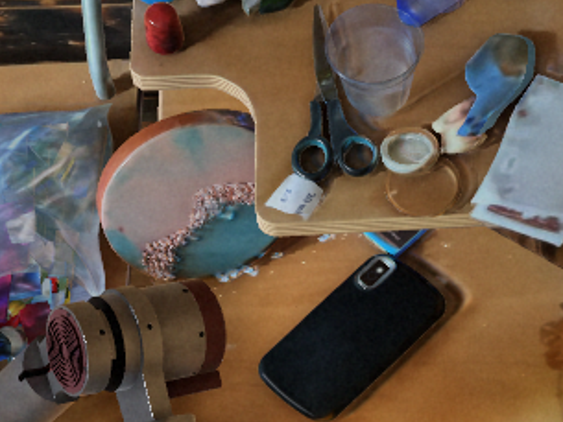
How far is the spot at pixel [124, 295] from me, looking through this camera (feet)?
around 6.7 feet

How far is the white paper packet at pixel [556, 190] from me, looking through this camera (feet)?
around 7.7 feet

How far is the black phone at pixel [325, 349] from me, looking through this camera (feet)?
around 8.0 feet

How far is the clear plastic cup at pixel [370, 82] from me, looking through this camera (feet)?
around 7.9 feet

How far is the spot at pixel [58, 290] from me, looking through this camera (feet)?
around 8.4 feet

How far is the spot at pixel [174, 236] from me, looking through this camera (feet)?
around 8.1 feet

